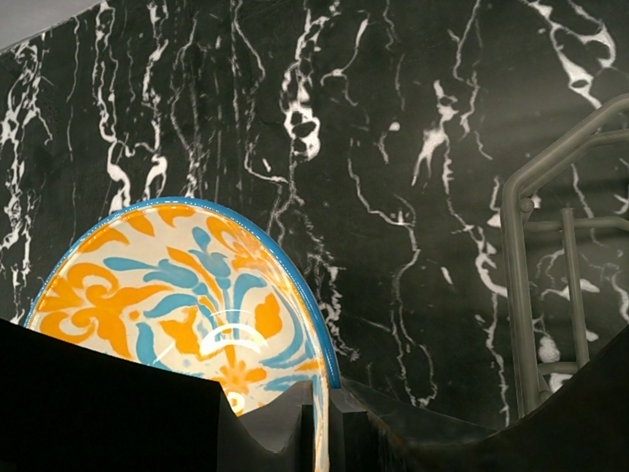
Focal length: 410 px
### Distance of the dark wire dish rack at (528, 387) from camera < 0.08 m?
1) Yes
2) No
2

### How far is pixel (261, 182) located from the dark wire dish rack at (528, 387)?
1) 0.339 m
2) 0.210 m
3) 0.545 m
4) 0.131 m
2

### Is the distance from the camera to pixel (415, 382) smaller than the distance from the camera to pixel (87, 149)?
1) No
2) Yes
2

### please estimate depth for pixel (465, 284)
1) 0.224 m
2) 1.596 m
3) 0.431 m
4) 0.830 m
1

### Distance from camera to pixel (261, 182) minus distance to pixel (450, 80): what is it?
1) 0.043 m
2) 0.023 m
1

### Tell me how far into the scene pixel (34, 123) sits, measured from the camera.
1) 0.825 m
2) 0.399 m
2

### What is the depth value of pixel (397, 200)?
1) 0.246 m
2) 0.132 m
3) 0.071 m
1

